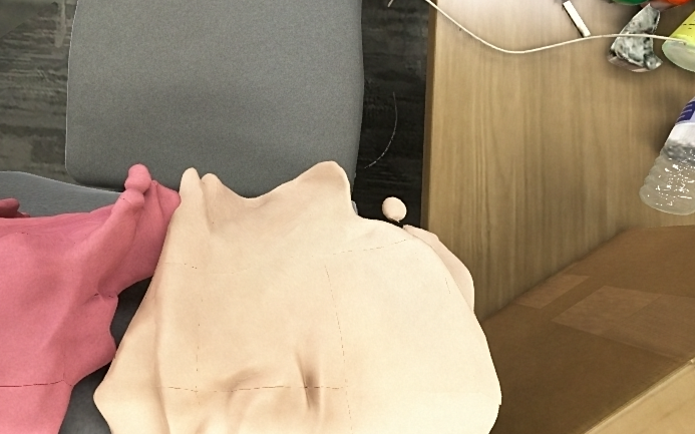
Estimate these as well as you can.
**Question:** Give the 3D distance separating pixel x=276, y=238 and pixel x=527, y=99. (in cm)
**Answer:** 48.4

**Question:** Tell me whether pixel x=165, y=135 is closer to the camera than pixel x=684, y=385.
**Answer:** No.

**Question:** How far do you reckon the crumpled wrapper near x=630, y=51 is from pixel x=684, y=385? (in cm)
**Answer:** 46.0

